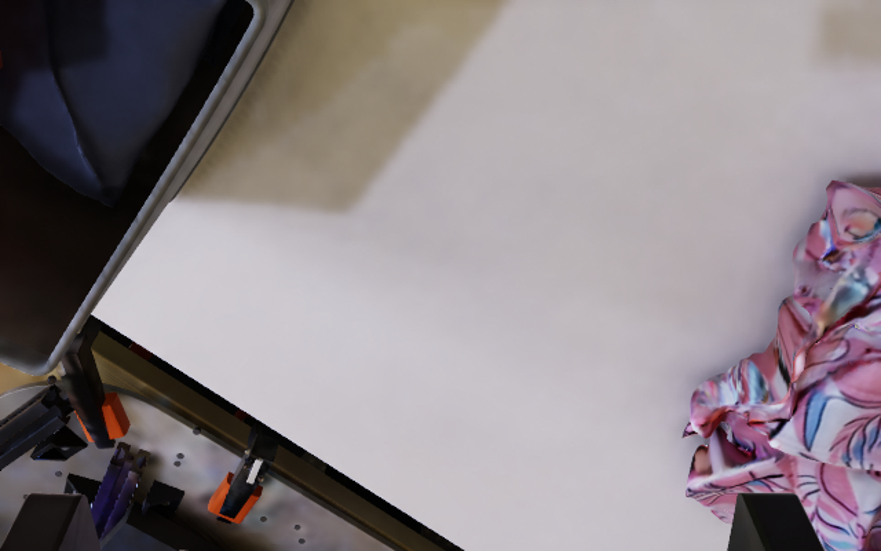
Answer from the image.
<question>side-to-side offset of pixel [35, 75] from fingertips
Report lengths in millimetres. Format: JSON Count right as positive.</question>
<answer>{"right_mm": -141}</answer>
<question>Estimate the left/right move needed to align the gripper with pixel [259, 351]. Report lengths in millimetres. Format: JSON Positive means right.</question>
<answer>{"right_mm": -84}</answer>
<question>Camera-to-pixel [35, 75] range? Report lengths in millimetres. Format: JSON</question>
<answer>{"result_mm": 326}</answer>
